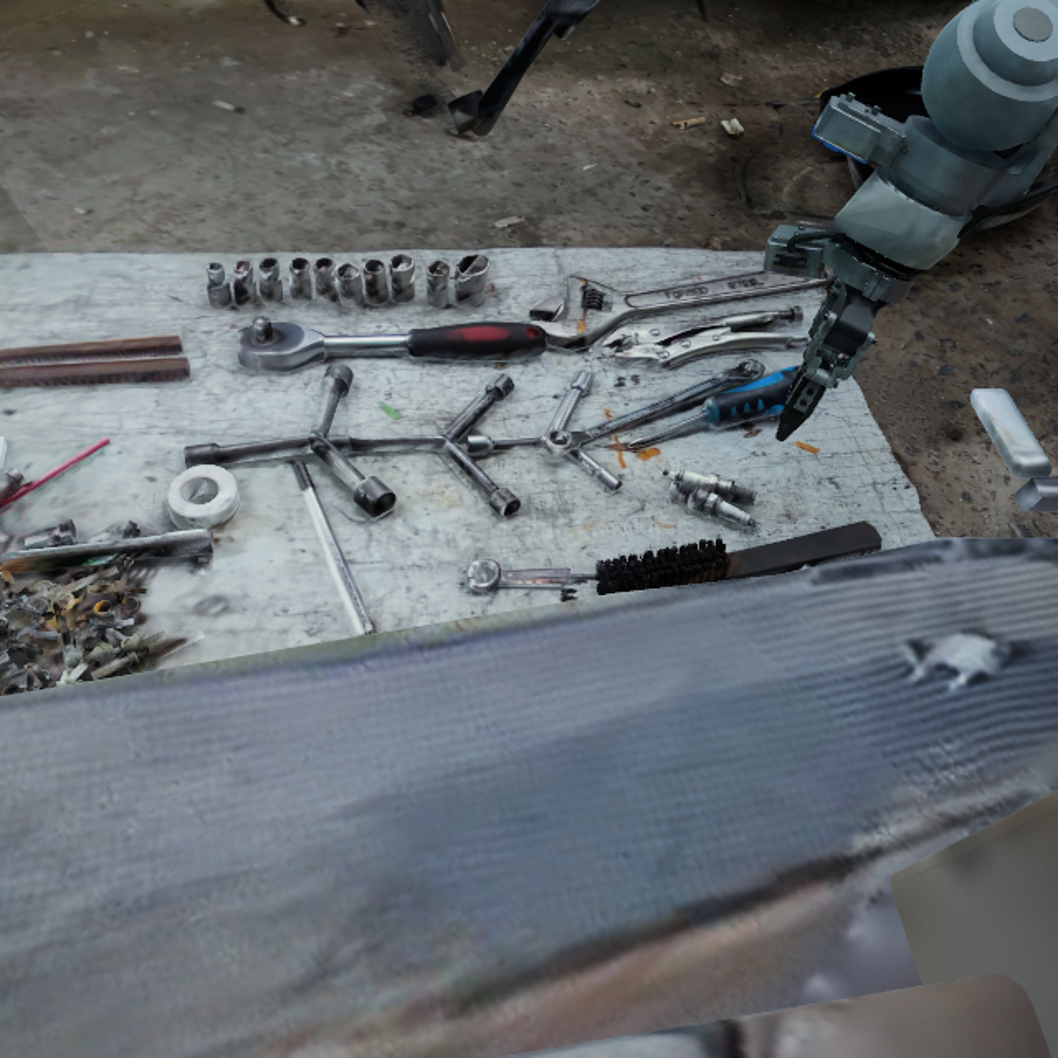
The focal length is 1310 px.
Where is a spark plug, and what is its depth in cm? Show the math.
Location: (744, 498)
Endpoints: (679, 469), (753, 501)
Apparent span = √((753 - 679)² + (501 - 469)²) = 81 px
Physical span ≈ 6.6 cm
Depth = focal length × physical span / apparent span = 1310 × 6.6 / 81 = 106.7 cm
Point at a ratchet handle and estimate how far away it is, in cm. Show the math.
Location: (500, 343)
Endpoints: (236, 344), (547, 344)
Apparent span = 547 - 236 = 311 px
Physical span ≈ 27.5 cm
Depth = focal length × physical span / apparent span = 1310 × 27.5 / 311 = 115.8 cm
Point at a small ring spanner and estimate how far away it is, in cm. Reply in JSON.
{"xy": [538, 574], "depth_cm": 102.6}
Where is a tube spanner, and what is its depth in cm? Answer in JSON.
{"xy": [197, 543], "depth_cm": 102.0}
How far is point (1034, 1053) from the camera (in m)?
0.47
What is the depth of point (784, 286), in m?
1.26
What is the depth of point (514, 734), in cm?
56.4
